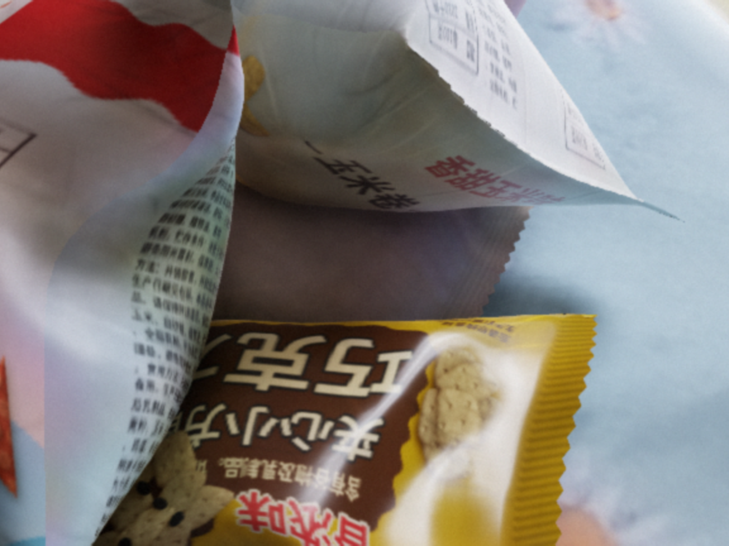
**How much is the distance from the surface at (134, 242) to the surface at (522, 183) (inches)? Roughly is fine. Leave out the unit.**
4

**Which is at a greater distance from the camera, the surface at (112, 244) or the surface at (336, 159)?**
surface at (336, 159)

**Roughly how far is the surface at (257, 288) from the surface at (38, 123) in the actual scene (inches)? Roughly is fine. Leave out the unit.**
3

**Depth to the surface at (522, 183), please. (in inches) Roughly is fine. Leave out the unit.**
12

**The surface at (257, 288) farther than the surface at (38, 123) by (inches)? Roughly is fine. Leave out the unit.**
3

